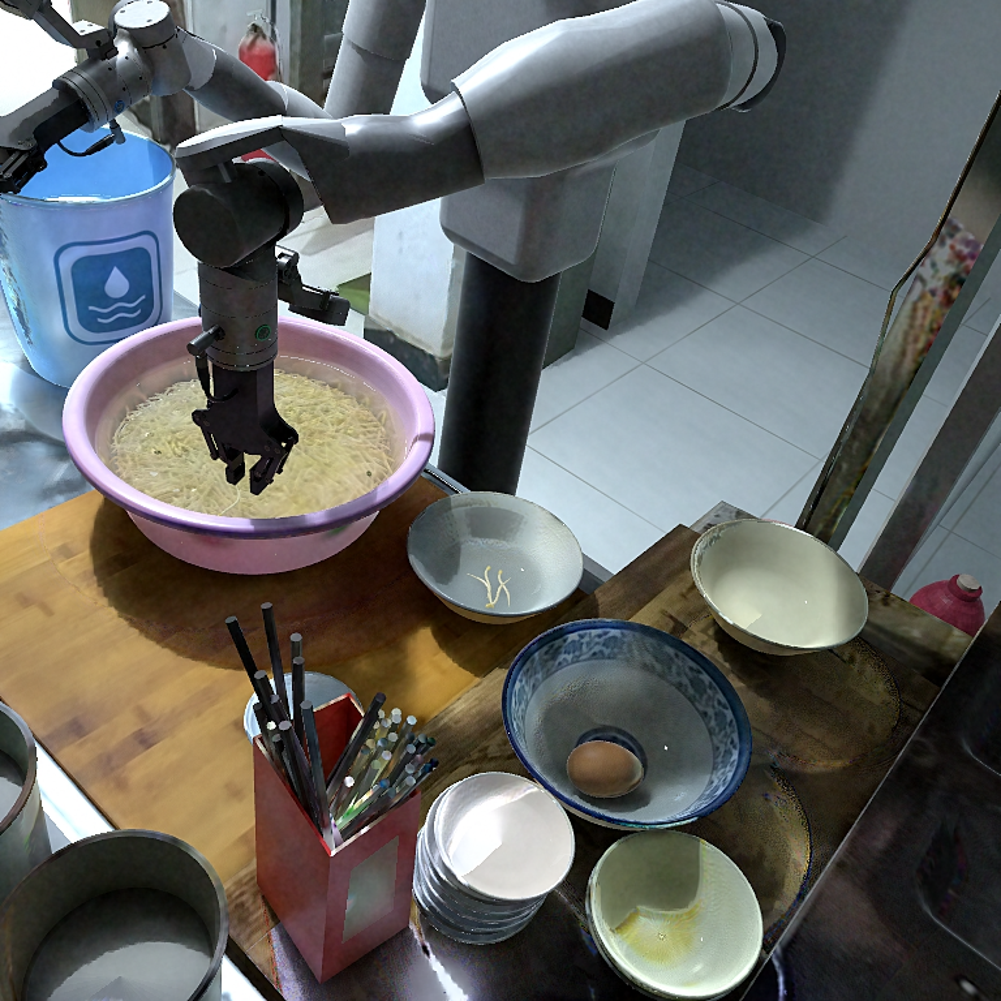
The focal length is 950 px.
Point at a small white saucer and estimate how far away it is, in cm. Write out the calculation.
Pixel: (527, 838)
Opposite edges: (435, 836), (574, 836)
Apparent size = 574 - 435 = 139 px
Physical size ≈ 9.7 cm
Depth = focal length × physical size / apparent size = 950 × 9.7 / 139 = 66.3 cm
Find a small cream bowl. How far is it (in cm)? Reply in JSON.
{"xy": [669, 883], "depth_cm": 68.9}
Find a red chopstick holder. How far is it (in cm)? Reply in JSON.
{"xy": [362, 885], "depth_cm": 58.0}
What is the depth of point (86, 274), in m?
1.005
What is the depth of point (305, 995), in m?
0.624
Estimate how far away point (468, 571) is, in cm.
94.9
